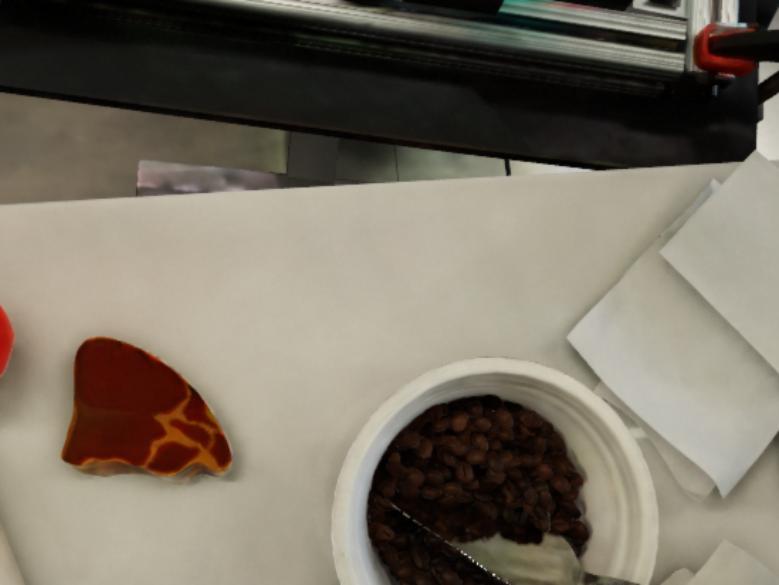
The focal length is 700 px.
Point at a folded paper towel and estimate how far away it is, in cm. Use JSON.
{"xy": [749, 310], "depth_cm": 38.4}
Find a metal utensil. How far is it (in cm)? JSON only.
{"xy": [498, 547], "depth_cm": 34.5}
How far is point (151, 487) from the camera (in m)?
0.361
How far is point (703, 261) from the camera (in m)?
0.385
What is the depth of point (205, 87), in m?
0.472
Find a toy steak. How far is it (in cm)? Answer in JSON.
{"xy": [131, 402], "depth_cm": 35.0}
